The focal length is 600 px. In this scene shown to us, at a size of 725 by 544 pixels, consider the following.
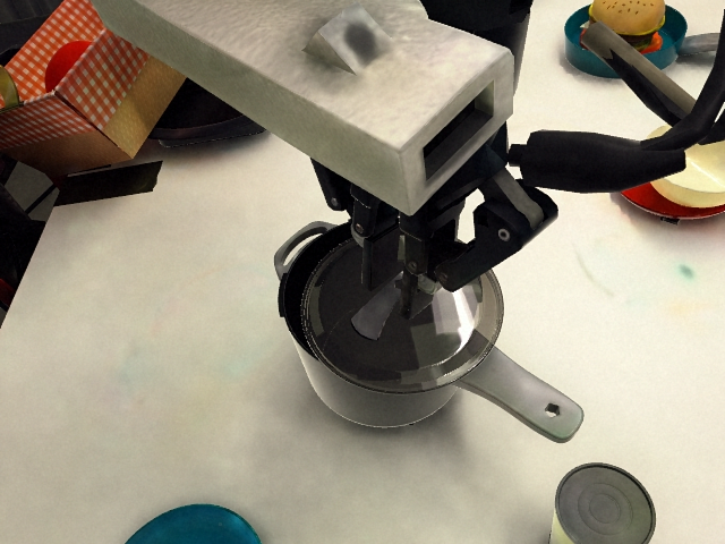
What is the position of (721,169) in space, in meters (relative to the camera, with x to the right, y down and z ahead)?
(0.276, -0.079, 0.464)

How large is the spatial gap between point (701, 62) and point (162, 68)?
0.530 metres

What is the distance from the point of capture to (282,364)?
1.423 feet

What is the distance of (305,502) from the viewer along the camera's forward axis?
0.364 metres

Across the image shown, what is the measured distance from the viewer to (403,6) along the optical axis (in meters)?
0.140

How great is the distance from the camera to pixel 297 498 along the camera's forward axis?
36.6 cm

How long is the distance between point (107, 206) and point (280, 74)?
0.518 meters

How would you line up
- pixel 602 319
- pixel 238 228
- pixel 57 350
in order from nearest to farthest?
pixel 602 319
pixel 57 350
pixel 238 228

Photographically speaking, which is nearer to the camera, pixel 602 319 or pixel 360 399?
pixel 360 399

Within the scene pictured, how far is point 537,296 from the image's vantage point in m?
0.434

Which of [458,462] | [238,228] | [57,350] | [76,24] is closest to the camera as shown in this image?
[458,462]

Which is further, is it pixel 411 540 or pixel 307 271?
pixel 307 271

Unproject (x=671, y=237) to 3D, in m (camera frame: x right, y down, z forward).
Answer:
(0.230, -0.026, 0.449)

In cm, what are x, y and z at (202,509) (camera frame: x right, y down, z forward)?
(-9.7, 14.3, 36.4)

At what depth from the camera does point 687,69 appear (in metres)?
0.580

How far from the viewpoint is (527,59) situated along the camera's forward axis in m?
0.639

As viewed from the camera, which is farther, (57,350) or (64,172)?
(64,172)

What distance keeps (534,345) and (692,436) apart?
0.106 meters

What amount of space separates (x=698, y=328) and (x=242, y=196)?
15.38 inches

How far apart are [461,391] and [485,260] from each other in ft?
0.566

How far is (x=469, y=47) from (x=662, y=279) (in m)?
0.358

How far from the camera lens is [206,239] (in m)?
0.538

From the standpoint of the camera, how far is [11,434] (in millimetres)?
434
